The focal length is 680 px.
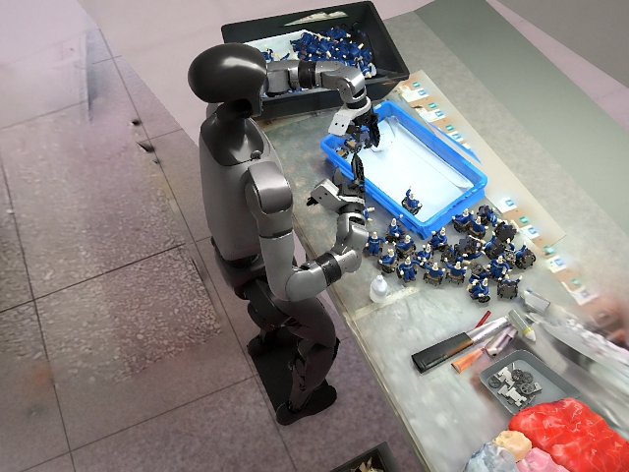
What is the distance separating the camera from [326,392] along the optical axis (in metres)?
2.13

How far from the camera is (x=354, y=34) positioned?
6.678ft

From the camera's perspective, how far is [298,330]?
1679mm

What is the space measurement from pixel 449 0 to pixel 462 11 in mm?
67

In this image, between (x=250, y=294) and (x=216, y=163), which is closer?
(x=216, y=163)

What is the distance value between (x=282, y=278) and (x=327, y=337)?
20.85 inches

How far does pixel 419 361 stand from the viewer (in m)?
1.38

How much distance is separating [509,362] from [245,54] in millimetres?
797

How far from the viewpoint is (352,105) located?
155.4cm

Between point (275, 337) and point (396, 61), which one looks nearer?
point (396, 61)

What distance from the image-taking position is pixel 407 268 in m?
1.49

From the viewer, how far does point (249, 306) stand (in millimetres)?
1612

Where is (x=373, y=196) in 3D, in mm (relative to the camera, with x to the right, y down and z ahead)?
(144, -96, 1645)

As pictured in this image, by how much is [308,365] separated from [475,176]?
2.240 feet

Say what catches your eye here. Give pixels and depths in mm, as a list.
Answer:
- toy (483, 274): 1478 mm
- blue tray (419, 130): 1739 mm

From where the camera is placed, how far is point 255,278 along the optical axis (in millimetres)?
1601

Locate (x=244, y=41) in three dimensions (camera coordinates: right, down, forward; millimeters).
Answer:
(-203, -561, 1965)
